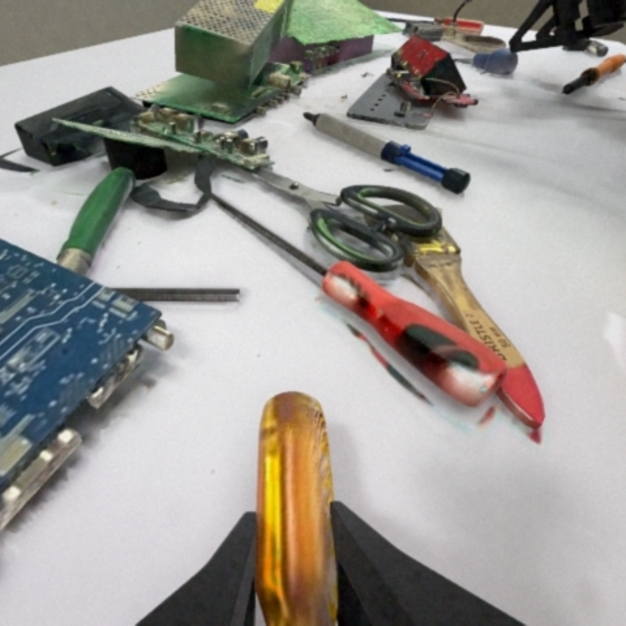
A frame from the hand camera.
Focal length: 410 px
horizontal and vertical gripper correction for the narrow green board at 231,144 (meters; positive means right and up) = [-0.037, +0.146]
the narrow green board at 231,144 depth value (meters) = 0.327
the red handled long screwdriver at 466,365 in-plane TCP correction (meters; use signs: + is right and up) = [+0.075, +0.022]
